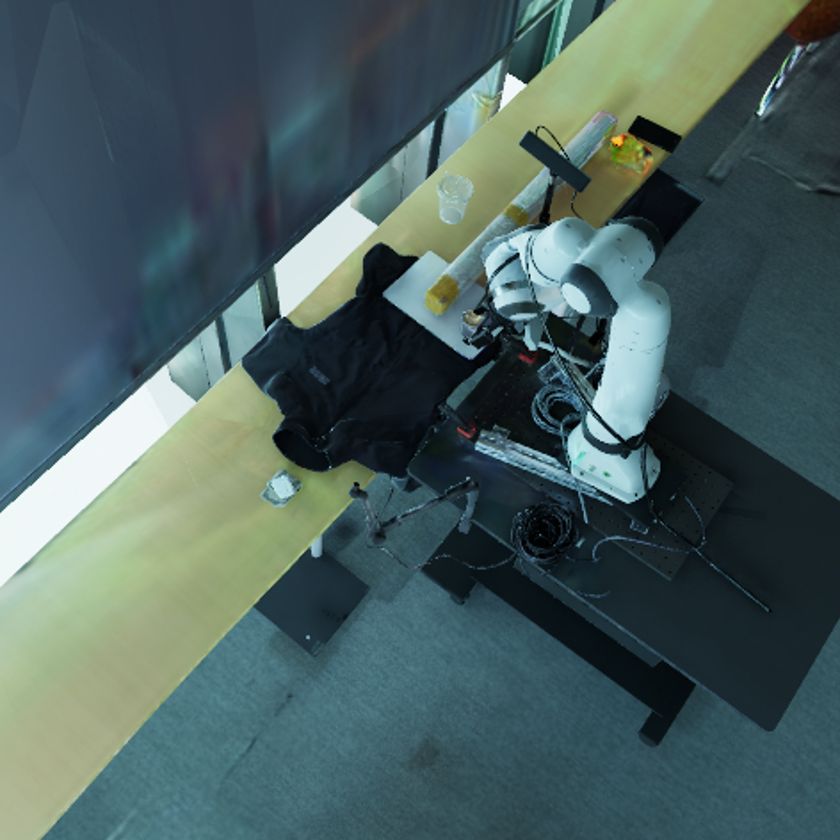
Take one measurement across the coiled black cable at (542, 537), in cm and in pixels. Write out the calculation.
True size ≈ 14.8 cm
Edge pixels: (515, 549), (574, 525)
Size in the image = √((574 − 515)² + (549 − 525)²) = 64 px
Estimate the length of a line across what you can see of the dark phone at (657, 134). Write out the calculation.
True size ≈ 14.9 cm
Edge pixels: (632, 122), (677, 145)
Size in the image = √((677 − 632)² + (145 − 122)²) = 51 px
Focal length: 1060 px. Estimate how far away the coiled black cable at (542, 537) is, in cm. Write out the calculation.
Depth = focal length × true size ÷ size in the image = 1060 × 14.8 ÷ 64 = 245.1 cm
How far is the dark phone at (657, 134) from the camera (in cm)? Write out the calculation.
Depth = focal length × true size ÷ size in the image = 1060 × 14.9 ÷ 51 = 309.7 cm
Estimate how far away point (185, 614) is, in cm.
237.4
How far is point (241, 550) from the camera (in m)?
2.449
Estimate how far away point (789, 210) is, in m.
3.897
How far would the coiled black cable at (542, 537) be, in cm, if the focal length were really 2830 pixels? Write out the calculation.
Depth = focal length × true size ÷ size in the image = 2830 × 14.8 ÷ 64 = 654.4 cm
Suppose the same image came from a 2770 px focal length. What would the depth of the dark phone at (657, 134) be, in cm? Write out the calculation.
Depth = focal length × true size ÷ size in the image = 2770 × 14.9 ÷ 51 = 809.3 cm
